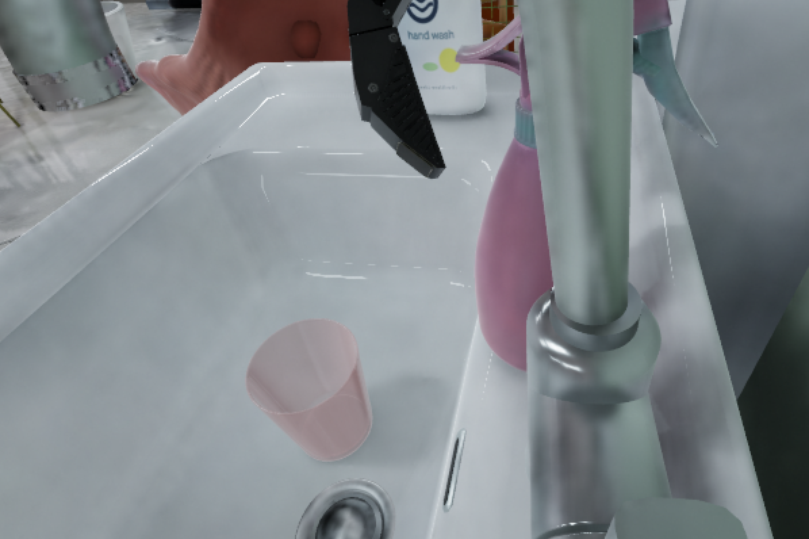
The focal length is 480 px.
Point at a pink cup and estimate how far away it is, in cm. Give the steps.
Location: (326, 386)
Edges: (270, 335), (369, 434)
Apparent size = sqrt((369 - 270)^2 + (434 - 335)^2) = 140 px
Physical size: about 11.1 cm
Distance from the camera = focal length * physical size / apparent size = 480 * 11.1 / 140 = 38.1 cm
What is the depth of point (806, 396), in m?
0.37
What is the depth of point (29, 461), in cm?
32.5
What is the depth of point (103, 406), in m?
0.37
